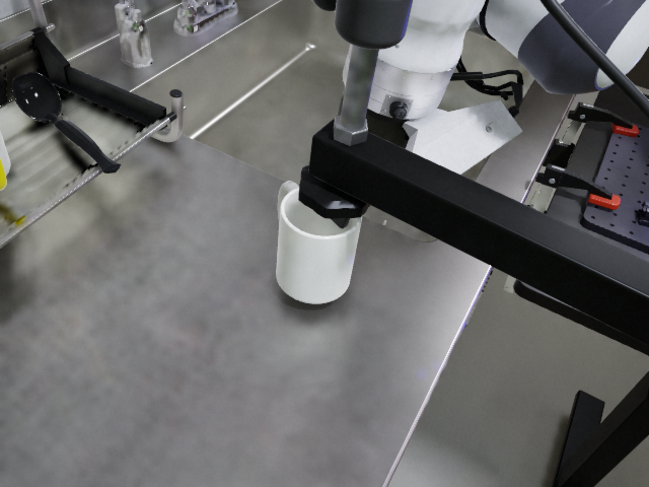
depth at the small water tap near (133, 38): 939 millimetres.
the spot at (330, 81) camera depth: 1330 millimetres.
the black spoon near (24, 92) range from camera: 767 millimetres.
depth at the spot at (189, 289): 662 millimetres.
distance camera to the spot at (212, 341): 618 millimetres.
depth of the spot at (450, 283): 713 millimetres.
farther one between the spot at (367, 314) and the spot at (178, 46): The spot at (178, 46).
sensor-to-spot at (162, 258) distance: 690 millimetres.
